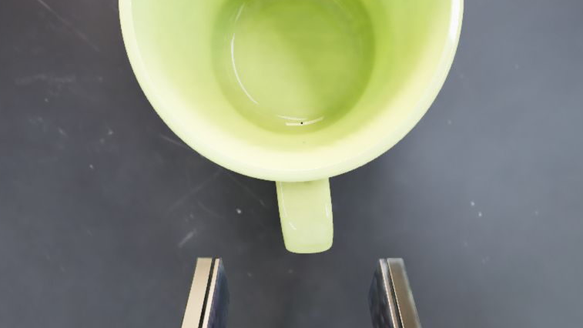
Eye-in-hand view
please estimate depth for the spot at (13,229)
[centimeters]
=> roughly 20.5 centimeters
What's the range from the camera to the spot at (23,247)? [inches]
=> roughly 8.1 inches
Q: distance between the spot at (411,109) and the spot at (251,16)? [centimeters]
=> roughly 10.8 centimeters
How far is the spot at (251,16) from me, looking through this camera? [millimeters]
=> roughly 176 millimeters
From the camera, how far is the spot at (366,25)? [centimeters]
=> roughly 17.0 centimeters
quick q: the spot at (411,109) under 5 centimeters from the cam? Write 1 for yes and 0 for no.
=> 0
